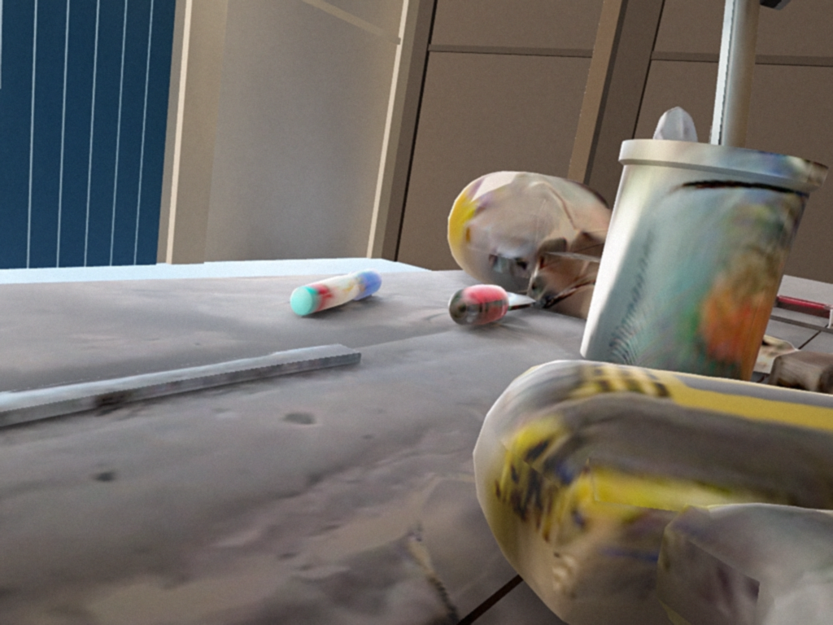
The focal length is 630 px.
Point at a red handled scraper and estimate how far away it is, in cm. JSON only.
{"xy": [468, 304], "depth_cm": 40.9}
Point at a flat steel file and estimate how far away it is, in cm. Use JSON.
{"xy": [161, 379], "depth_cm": 23.7}
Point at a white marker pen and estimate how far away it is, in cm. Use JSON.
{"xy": [308, 300], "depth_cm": 38.4}
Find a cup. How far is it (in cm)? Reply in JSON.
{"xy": [705, 299], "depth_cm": 32.9}
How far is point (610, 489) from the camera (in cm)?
12.1
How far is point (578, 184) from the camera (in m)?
0.595
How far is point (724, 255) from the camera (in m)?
0.323
